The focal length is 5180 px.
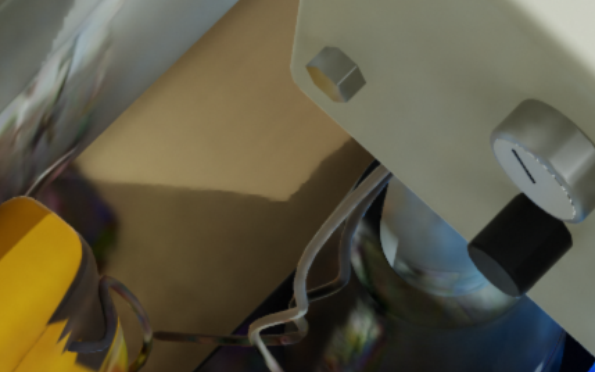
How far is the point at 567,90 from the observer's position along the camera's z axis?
215.1cm

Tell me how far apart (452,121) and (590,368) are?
593mm

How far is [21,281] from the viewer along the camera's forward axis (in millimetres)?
2679

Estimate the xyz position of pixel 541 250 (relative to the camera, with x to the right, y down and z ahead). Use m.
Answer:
(0.107, 0.028, 2.274)

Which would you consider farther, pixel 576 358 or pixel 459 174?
pixel 576 358

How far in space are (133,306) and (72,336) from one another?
0.051 m

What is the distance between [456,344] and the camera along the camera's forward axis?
8.813 feet

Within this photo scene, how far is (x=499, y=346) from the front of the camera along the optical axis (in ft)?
8.872

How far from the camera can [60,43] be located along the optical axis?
274.2 centimetres

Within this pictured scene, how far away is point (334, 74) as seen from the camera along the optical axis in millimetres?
2329

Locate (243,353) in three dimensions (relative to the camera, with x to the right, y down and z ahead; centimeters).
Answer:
(-3.0, 9.2, 285.5)

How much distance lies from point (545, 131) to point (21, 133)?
0.691 metres

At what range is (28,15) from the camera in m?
2.652

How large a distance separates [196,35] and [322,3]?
666mm

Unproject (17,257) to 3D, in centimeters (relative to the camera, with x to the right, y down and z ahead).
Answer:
(-14.5, 3.7, 268.3)

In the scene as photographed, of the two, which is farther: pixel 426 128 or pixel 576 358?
pixel 576 358

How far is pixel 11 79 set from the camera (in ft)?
8.913

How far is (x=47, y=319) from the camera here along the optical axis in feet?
8.849

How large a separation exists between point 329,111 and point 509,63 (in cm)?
24.6

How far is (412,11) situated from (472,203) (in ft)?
0.520
